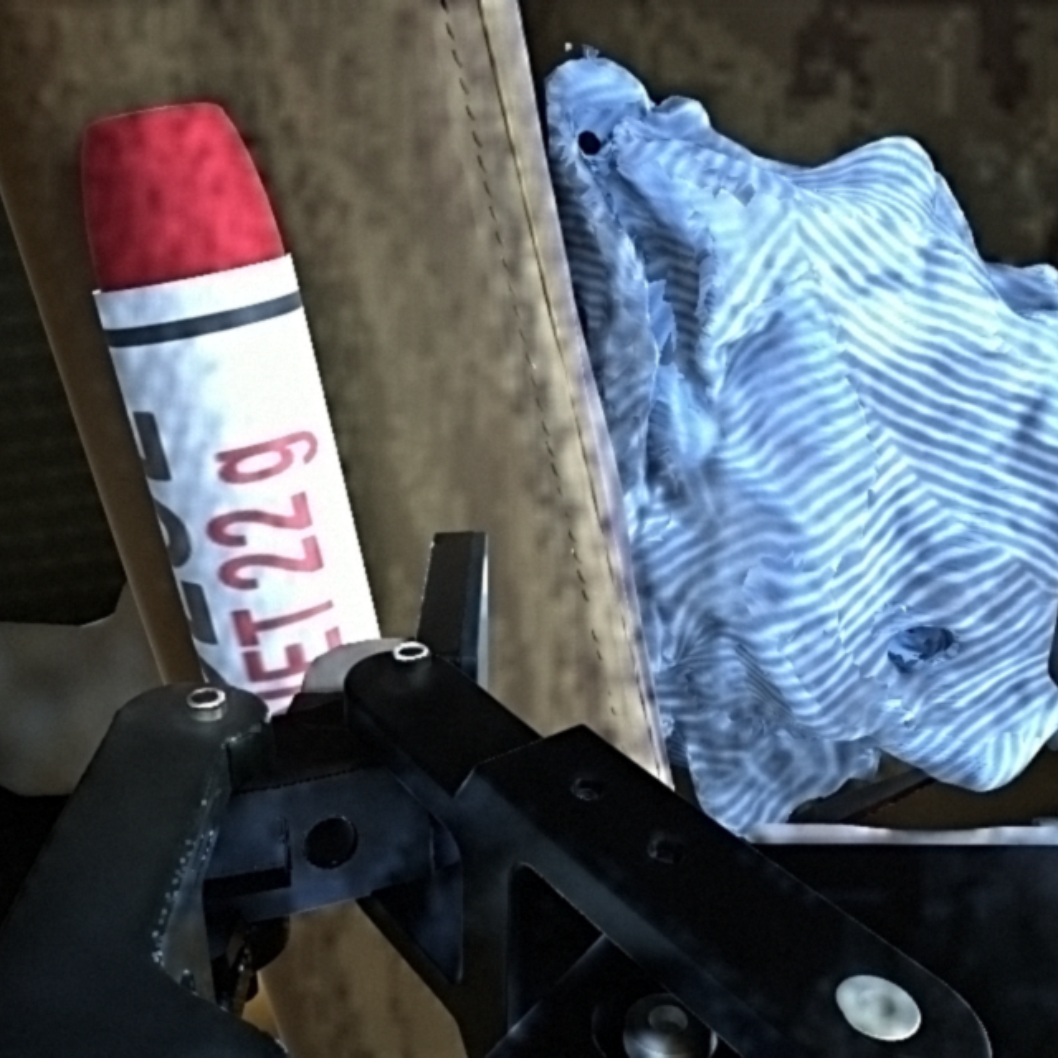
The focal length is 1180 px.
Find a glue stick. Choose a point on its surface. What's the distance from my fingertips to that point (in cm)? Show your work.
Where the fingertips would meet: at (759, 576), depth ≈ 17.2 cm
Glue stick: at (260, 476), depth ≈ 20.6 cm
Ahead = object depth − fingertip depth = 20.6 − 17.2 = 3.4 cm
Right of the fingertips ≈ -8.0 cm
Down from the fingertips ≈ -1.6 cm
Total distance = √(ahead² + right² + down²) = √(3.4² + (-8.0)² + (-1.6)²) = 8.8 cm
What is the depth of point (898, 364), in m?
0.391
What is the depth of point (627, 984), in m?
0.083
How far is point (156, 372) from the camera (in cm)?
20.0
